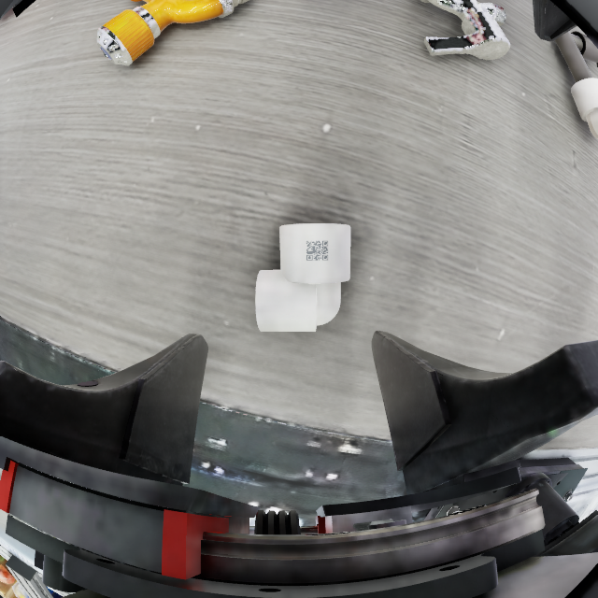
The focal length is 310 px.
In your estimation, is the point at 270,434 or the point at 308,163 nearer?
the point at 308,163

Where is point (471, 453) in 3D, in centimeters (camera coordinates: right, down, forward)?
(4.4, 4.0, 6.4)

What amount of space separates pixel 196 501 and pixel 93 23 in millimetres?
327

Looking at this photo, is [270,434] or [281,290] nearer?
[281,290]

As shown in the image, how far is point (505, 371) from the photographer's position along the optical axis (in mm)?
200

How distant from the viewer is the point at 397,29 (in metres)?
0.158

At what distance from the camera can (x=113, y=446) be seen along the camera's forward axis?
0.216 feet

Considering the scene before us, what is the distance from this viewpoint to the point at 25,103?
15.6cm

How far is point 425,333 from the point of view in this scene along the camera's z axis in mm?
193

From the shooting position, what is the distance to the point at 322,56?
0.163 metres

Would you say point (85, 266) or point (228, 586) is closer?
point (228, 586)

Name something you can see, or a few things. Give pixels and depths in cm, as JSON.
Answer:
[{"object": "white pipe elbow", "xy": [277, 306], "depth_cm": 15.3}, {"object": "water faucet", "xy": [477, 32], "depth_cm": 13.6}]

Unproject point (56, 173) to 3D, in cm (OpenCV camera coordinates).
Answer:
(-18.1, -9.4, 17.0)

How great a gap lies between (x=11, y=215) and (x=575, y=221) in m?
0.469

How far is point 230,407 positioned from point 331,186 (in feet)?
0.516

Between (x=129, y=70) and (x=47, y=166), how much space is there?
9.6cm

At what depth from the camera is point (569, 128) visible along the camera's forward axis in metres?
0.169

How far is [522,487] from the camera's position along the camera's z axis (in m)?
0.184
